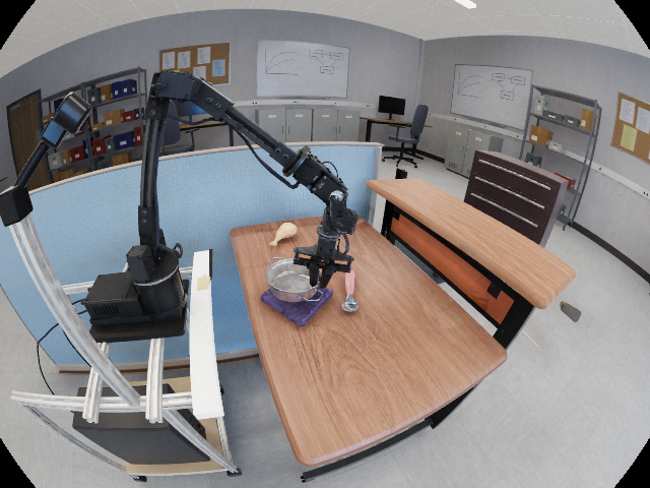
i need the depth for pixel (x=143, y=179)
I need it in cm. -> approximately 29.8 cm
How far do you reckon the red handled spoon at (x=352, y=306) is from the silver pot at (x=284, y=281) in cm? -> approximately 13.5 cm
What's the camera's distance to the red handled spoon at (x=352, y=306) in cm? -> approximately 46.8 cm
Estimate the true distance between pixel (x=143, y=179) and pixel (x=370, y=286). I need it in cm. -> approximately 45.3 cm
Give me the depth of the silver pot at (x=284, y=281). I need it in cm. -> approximately 47.9 cm
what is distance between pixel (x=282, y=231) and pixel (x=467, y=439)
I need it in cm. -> approximately 100.0 cm
